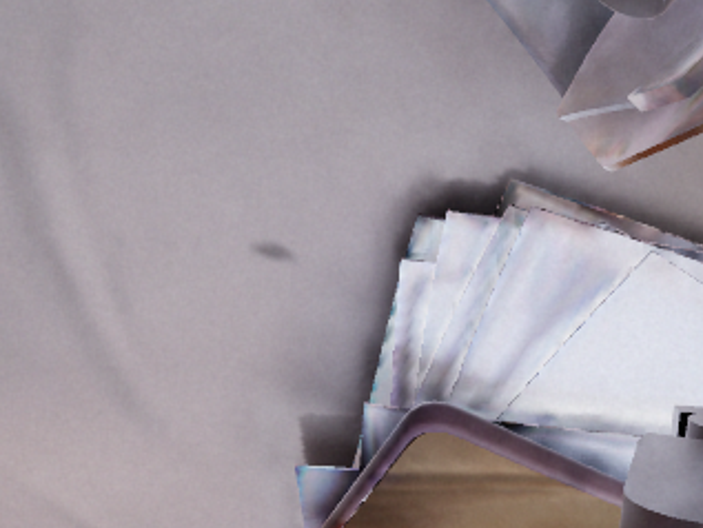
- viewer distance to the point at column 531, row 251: 17.4 centimeters
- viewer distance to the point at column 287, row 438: 24.8 centimeters
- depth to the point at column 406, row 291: 19.3 centimeters
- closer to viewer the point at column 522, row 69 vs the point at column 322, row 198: The point at column 522, row 69
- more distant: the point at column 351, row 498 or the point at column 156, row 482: The point at column 156, row 482
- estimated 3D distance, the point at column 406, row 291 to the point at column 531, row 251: 3.5 centimeters
